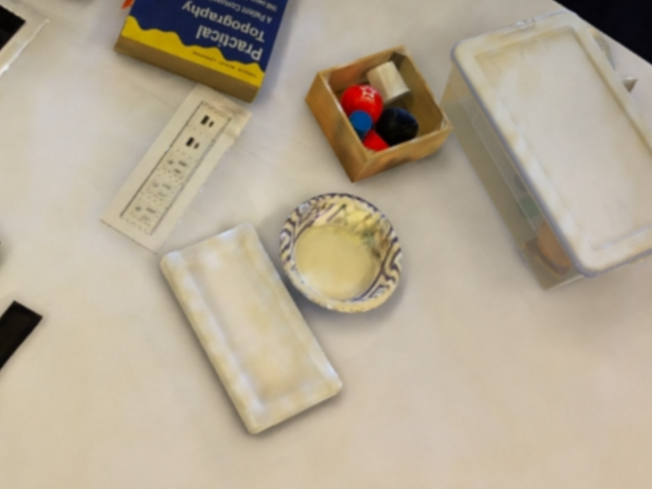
the blue patterned bowl near column 334, row 255 depth from viewpoint: 1.26 metres
the clear container near column 540, row 241 depth from viewpoint: 1.28 metres
pixel column 351, row 146 depth from viewpoint: 1.28 metres
pixel column 412, row 337 depth from viewpoint: 1.24 metres
the white rectangular slab near column 219, row 302 depth from viewpoint: 1.17 metres
